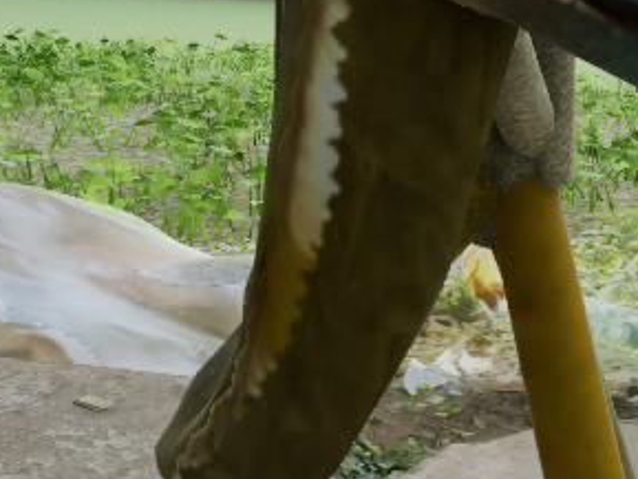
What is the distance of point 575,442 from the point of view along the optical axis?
1.171 feet

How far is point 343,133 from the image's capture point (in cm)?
31.9

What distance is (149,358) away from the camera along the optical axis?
1.348 metres

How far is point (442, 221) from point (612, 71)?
0.068 metres

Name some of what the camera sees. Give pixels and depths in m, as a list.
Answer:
- brown cover [343,206]: 0.320 m

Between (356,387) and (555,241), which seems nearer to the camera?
(356,387)

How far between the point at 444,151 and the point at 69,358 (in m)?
1.062

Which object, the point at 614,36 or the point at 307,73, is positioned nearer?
the point at 614,36

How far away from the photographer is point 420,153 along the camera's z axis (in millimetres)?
316

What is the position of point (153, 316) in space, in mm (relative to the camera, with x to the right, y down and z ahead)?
(-216, 102, 1453)

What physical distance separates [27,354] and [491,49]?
1.097 metres

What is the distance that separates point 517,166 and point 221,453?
147mm

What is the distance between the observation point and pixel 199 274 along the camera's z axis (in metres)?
1.520

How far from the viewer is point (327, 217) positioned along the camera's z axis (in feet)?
1.055

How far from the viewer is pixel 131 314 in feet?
4.645

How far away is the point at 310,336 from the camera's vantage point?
0.324 metres

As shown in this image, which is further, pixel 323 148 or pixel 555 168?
pixel 555 168

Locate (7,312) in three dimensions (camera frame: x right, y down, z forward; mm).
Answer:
(-375, 89, 1351)
